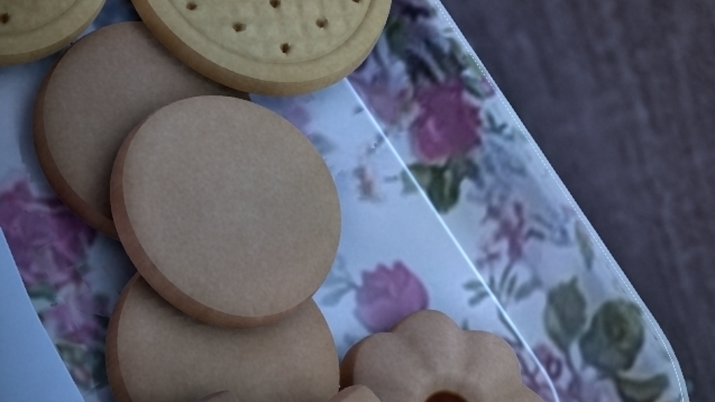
The breadth of the light brown round cookie at 189,200 is about 4.3 centimeters.
The estimated depth of the light brown round cookie at 189,200 from the camera is 55.7 centimeters.
